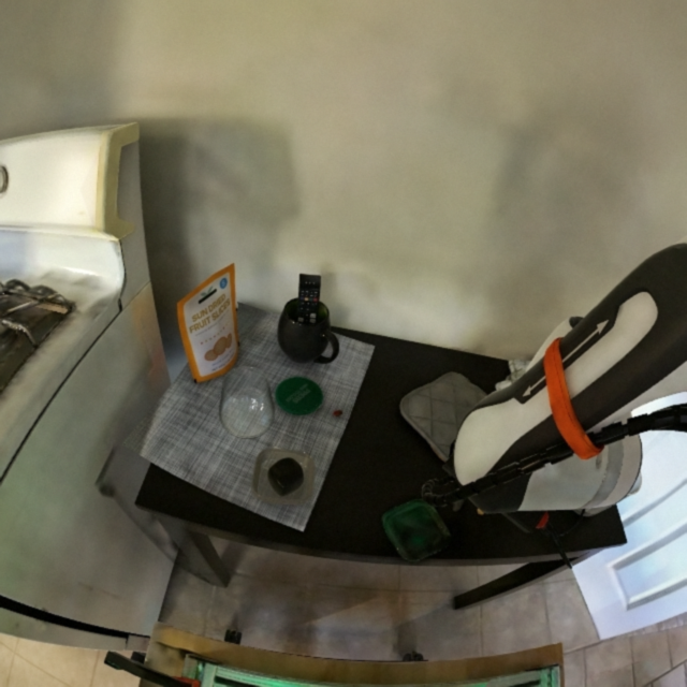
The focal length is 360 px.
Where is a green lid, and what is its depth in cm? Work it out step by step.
Location: (308, 392)
Endpoints: (274, 396), (323, 396)
Span in the image = 323 - 274 = 49 px
Actual span ≈ 8.8 cm
Distance = focal length × actual span / span in the image = 360 × 8.8 / 49 = 64.7 cm
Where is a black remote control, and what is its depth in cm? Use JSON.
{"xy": [310, 294], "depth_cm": 66.0}
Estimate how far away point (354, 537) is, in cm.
46.5
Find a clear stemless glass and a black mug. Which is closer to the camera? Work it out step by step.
Clear stemless glass: at (252, 420), depth ≈ 50.5 cm
Black mug: at (290, 334), depth ≈ 64.5 cm
Compare the depths: 50.5 < 64.5
Closer: clear stemless glass
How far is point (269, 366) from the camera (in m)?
0.69
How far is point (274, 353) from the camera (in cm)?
71.6
